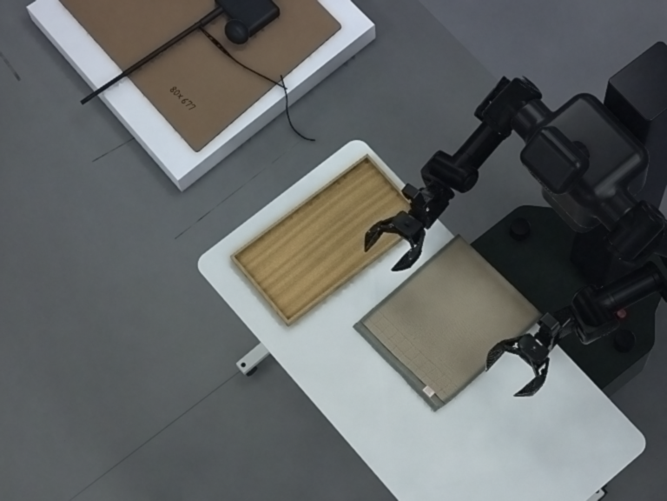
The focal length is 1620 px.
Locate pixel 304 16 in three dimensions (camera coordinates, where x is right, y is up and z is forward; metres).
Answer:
(-0.100, 0.802, 5.559)

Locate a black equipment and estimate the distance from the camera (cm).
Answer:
(251, 13), 551.8 cm

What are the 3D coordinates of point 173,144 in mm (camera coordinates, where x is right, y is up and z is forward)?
(-537, 353, 5415)

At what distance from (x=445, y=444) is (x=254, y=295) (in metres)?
0.668

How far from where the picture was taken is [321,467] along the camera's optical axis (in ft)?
16.637

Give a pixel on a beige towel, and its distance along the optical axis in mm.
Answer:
(449, 334), 4377 mm

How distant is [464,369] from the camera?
14.226 ft

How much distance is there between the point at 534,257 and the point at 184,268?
1176 mm

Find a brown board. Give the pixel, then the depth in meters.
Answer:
[204,76], 5.494 meters

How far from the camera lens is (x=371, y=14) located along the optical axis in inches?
223.15

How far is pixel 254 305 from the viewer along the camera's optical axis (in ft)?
14.577

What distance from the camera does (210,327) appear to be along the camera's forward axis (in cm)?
526.6

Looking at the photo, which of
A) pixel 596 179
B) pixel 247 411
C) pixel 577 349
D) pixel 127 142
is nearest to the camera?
pixel 596 179

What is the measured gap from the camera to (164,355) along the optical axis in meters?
5.240

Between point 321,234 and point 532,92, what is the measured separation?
797 millimetres

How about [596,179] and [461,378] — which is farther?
[461,378]

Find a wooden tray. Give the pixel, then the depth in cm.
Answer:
(324, 189), 454.3 cm

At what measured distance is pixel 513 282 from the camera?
493.5cm

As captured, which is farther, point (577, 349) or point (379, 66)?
point (379, 66)

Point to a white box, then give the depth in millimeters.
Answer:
[147,116], 5460 millimeters

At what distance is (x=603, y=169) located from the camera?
12.845 ft

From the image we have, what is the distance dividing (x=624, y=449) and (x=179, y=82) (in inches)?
82.79
